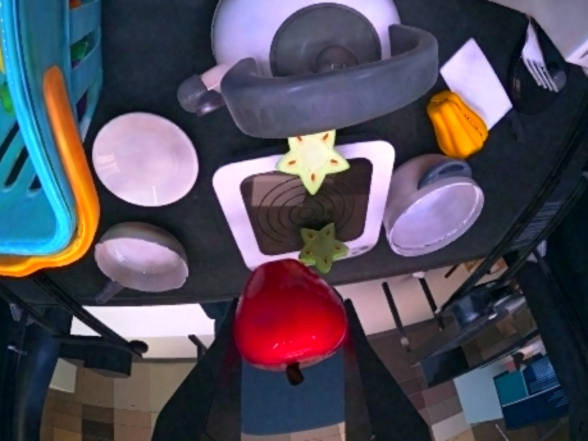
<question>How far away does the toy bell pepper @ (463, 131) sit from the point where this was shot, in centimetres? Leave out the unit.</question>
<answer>19.7</answer>
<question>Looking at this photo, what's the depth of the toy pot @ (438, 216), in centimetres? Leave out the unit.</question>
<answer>31.7</answer>
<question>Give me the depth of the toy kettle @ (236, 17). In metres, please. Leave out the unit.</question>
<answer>0.110</answer>
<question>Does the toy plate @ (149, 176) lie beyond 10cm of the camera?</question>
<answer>yes</answer>
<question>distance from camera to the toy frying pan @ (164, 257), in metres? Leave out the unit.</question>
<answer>0.321</answer>
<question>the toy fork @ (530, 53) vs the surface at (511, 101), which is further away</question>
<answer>surface at (511, 101)</answer>
